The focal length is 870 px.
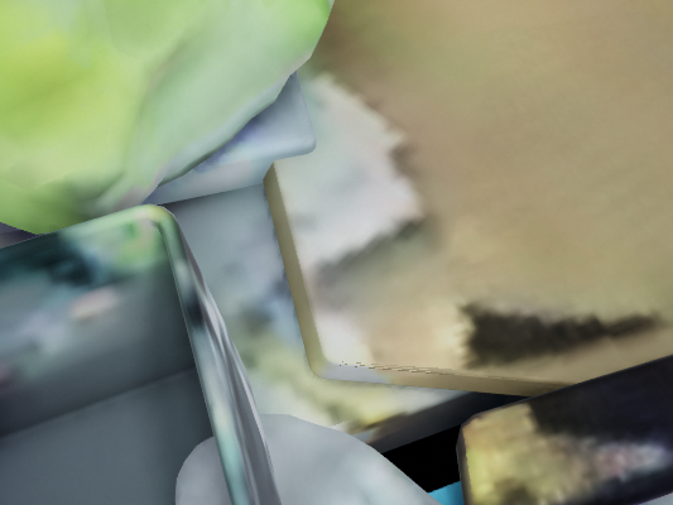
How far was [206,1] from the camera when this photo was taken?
7.76 inches

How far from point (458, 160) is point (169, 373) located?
0.100 meters

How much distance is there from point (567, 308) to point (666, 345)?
0.086ft

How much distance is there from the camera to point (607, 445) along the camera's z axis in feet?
0.669

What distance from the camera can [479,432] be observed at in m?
0.203

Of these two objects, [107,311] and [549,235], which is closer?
[107,311]

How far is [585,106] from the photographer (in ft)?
0.856

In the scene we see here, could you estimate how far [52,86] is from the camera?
0.610ft

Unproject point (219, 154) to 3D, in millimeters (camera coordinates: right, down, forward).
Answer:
(-32, -27, 238)

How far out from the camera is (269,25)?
0.691 ft

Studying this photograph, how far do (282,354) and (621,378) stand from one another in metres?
0.085

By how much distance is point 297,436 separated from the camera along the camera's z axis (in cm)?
21.0

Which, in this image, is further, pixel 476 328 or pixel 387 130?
pixel 387 130

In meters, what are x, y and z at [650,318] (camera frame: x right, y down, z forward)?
(0.082, 0.017, 0.226)

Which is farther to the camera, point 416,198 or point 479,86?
point 479,86

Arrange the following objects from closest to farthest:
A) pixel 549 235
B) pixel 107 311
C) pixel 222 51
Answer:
pixel 107 311
pixel 222 51
pixel 549 235

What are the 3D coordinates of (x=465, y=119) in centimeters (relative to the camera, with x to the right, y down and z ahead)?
(3.8, -3.9, 25.5)

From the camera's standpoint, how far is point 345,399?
22.0 centimetres

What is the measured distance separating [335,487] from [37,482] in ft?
0.224

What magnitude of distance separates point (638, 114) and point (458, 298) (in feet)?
0.286

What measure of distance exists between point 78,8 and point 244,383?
90 mm

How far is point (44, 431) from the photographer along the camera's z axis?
0.205 metres

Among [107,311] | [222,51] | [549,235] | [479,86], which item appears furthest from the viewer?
[479,86]
